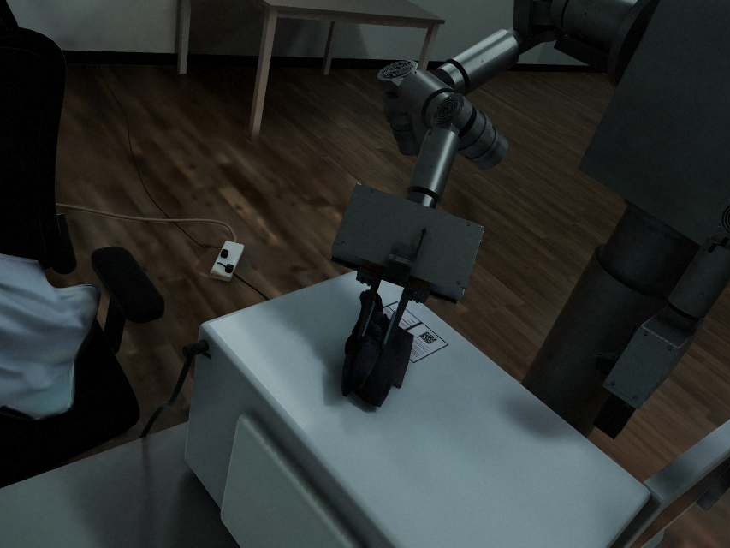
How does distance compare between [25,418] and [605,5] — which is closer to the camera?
[605,5]

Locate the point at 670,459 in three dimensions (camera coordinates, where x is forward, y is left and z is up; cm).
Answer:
(214.6, -108.6, -65.9)

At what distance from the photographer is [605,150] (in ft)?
2.974

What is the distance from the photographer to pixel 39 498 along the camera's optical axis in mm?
735

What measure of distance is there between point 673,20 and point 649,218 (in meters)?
0.266

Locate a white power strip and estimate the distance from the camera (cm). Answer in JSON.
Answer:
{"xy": [234, 255], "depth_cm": 244.0}

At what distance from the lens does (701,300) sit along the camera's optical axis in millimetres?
650

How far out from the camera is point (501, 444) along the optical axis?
0.631 meters

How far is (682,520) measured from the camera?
76.17 inches

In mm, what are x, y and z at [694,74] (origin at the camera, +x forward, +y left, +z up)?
(791, -432, 261)

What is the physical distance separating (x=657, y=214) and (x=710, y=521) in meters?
1.577

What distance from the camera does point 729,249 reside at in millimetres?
633

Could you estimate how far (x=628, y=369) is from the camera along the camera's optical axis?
652mm

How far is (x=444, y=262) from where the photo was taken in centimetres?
65.9

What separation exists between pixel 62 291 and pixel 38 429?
1.145 feet

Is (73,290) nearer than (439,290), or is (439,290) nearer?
(439,290)

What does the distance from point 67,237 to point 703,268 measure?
1302mm

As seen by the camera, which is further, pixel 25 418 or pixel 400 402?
pixel 25 418

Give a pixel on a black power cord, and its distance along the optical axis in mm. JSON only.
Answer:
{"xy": [192, 353], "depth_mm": 645}
